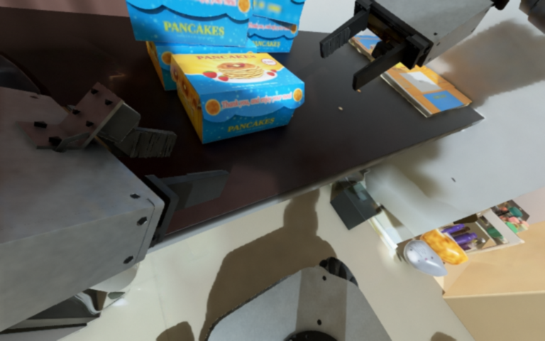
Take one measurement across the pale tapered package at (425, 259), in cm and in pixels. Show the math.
Real size ≈ 12.1 cm
Edge pixels: (416, 269), (434, 251)
Size in the image = √((434 − 416)² + (269 − 251)²) = 25 px
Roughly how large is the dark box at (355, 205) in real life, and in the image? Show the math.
Real size ≈ 19.5 cm
Edge pixels: (339, 216), (370, 195)
Size in the image = √((370 − 339)² + (216 − 195)²) = 37 px
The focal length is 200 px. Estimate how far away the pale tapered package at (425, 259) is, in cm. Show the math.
Depth = focal length × real size ÷ size in the image = 200 × 12.1 ÷ 25 = 96.8 cm
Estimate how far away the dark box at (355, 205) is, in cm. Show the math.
Depth = focal length × real size ÷ size in the image = 200 × 19.5 ÷ 37 = 105.4 cm
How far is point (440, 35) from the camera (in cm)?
25.7
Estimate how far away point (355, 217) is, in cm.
101.7
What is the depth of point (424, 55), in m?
0.278
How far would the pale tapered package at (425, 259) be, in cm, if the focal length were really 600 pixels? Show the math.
Depth = focal length × real size ÷ size in the image = 600 × 12.1 ÷ 25 = 290.4 cm
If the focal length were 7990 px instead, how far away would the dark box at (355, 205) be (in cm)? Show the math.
Depth = focal length × real size ÷ size in the image = 7990 × 19.5 ÷ 37 = 4210.9 cm
